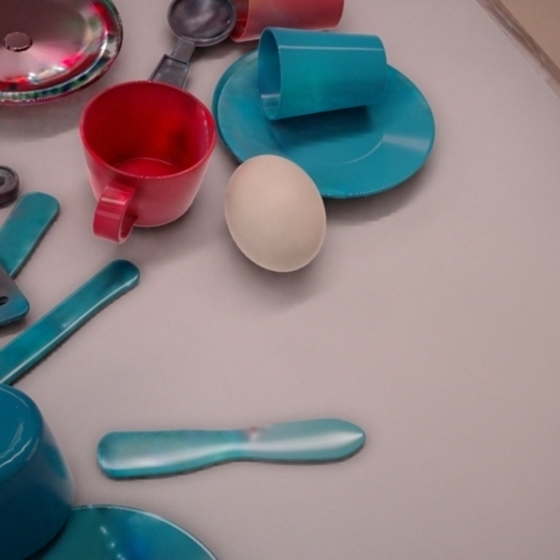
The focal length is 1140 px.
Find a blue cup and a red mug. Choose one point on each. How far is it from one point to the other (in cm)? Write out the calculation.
Blue cup: at (285, 82), depth ≈ 51.4 cm
Red mug: at (163, 166), depth ≈ 52.5 cm
Offset in the image plane ≈ 6.7 cm
Depth offset = 52.5 − 51.4 = 1.1 cm
Total distance = √(offset in the image plane² + depth offset²) = √(6.7² + 1.1²) = 6.8 cm
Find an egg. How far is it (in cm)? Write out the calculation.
Pixel: (287, 217)
Edge pixels: (248, 159), (302, 266)
Size in the image = √((302 − 248)² + (266 − 159)²) = 120 px
Actual size ≈ 5.2 cm
Distance = focal length × actual size ÷ size in the image = 1140 × 5.2 ÷ 120 = 49.4 cm
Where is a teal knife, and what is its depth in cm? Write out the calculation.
Pixel: (161, 454)
Edge pixels: (97, 455), (365, 438)
Size in the image = √((365 − 97)² + (455 − 438)²) = 269 px
Actual size ≈ 10.4 cm
Distance = focal length × actual size ÷ size in the image = 1140 × 10.4 ÷ 269 = 44.1 cm
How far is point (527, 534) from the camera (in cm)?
43.8
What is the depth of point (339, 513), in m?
0.43
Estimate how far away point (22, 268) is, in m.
0.48
